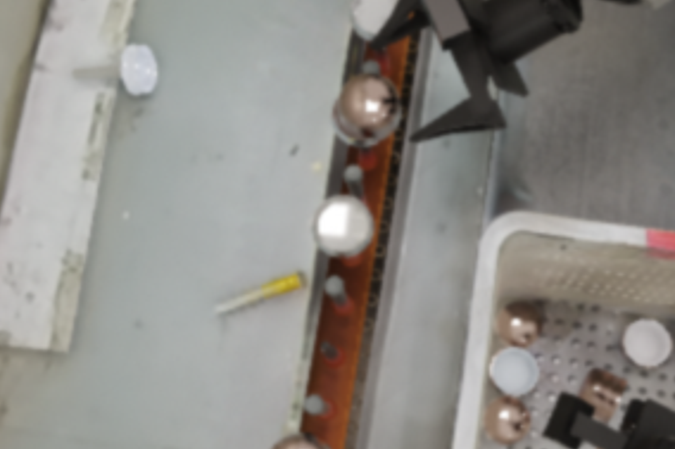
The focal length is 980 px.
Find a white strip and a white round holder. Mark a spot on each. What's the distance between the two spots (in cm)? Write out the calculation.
White strip: pixel (13, 300), depth ≈ 101.2 cm
White round holder: pixel (134, 77), depth ≈ 103.3 cm
Gap in the image plane ≈ 26.2 cm
Depth gap = 103.3 − 101.2 = 2.1 cm
Straight-line distance = √(gap in the image plane² + depth gap²) = √(26.2² + 2.1²) = 26.3 cm
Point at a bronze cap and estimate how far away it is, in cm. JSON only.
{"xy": [357, 115], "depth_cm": 83.6}
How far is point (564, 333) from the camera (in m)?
1.157
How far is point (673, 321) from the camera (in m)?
1.157
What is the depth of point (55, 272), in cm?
101.9
